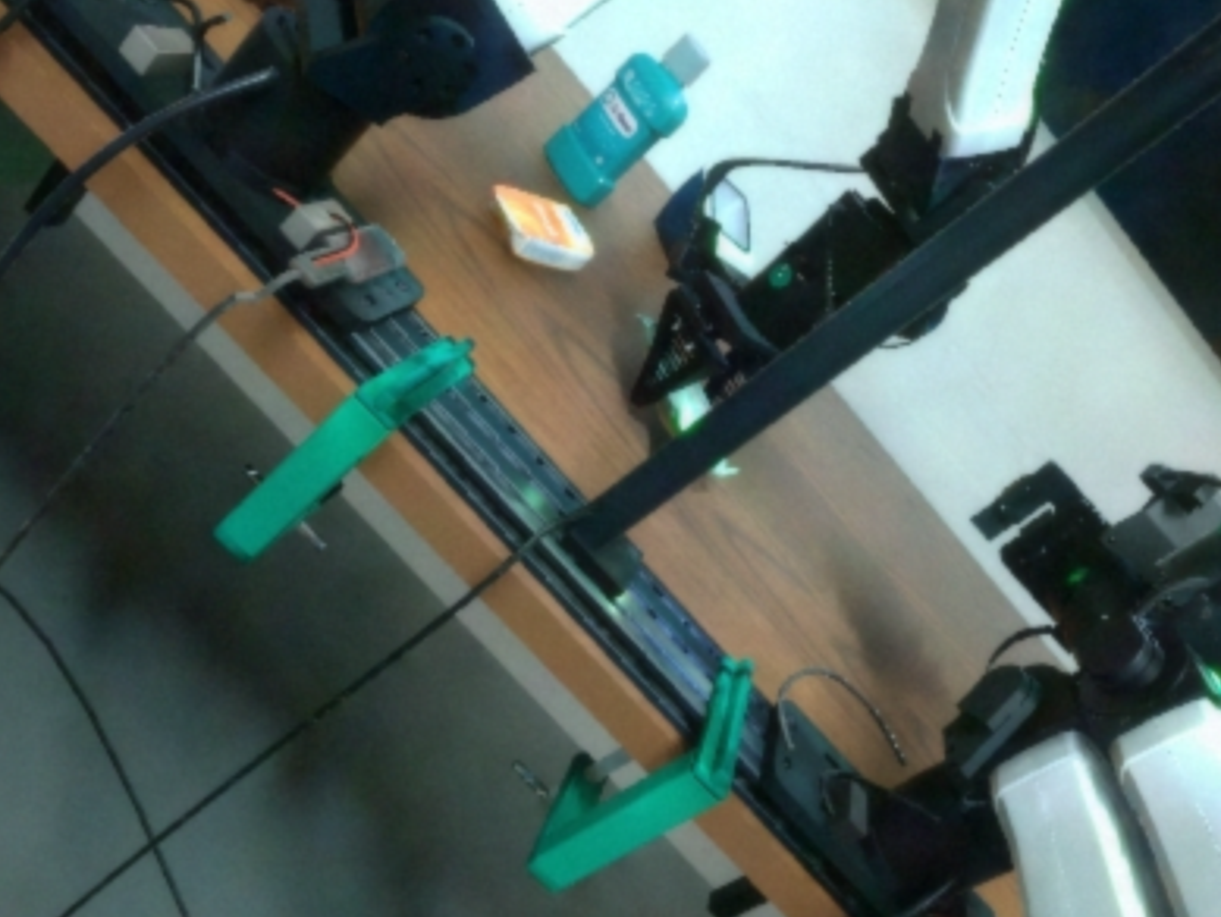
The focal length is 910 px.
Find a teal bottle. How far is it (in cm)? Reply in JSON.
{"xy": [601, 130], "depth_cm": 82.3}
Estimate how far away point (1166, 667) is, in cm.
42.8
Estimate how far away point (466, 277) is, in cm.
59.6
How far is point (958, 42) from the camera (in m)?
0.494
